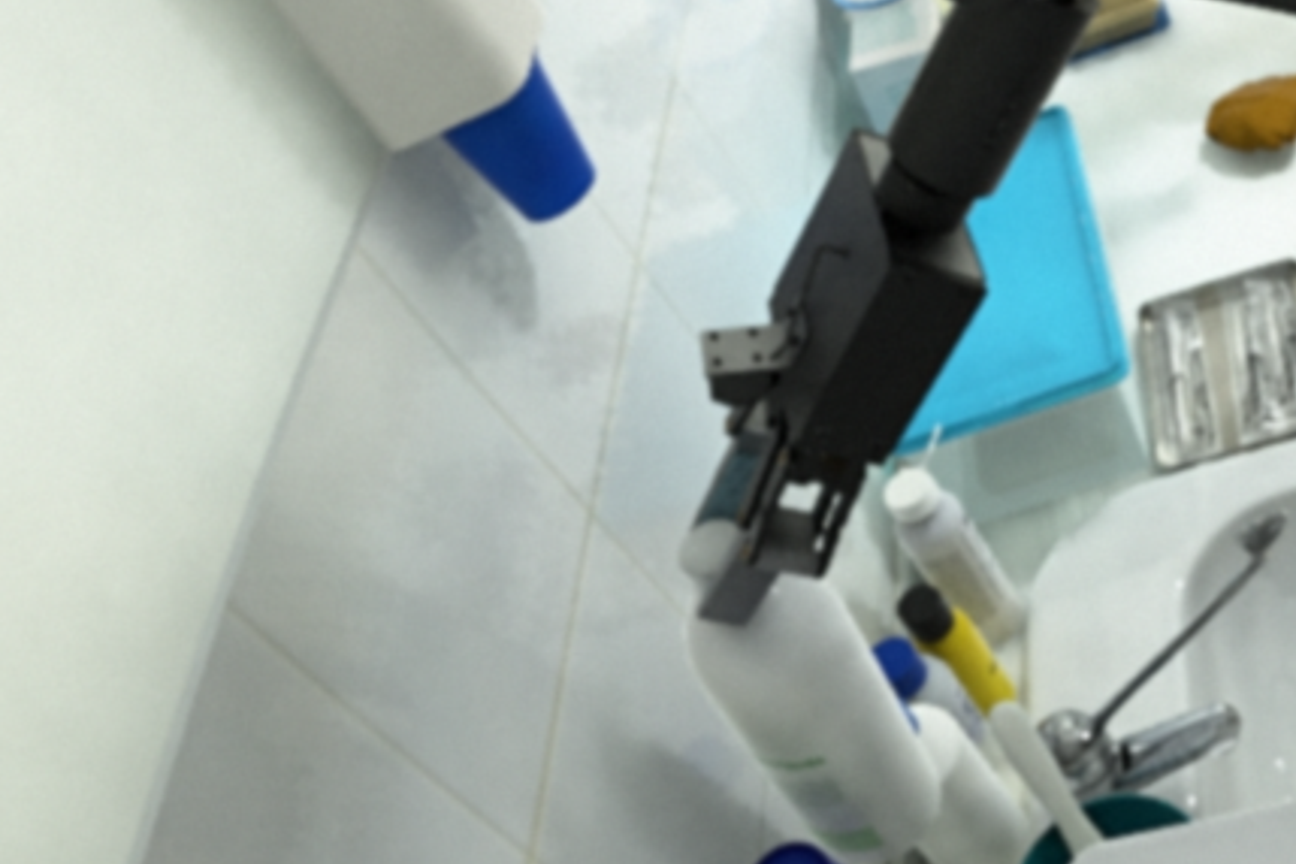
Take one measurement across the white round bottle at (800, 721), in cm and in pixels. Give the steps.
Actual size ≈ 8.0 cm
Endpoints: (747, 752), (884, 673)
Size in pixels = √((884 - 747)² + (752 - 673)²) = 158 px
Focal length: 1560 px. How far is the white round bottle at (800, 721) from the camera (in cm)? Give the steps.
Depth = focal length · actual size / size in pixels = 1560 · 8.0 / 158 = 79.0 cm
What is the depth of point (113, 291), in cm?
54.6
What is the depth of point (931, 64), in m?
0.539
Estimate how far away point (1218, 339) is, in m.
1.225
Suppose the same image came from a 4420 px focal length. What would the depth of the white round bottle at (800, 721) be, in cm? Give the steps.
Depth = focal length · actual size / size in pixels = 4420 · 8.0 / 158 = 223.8 cm
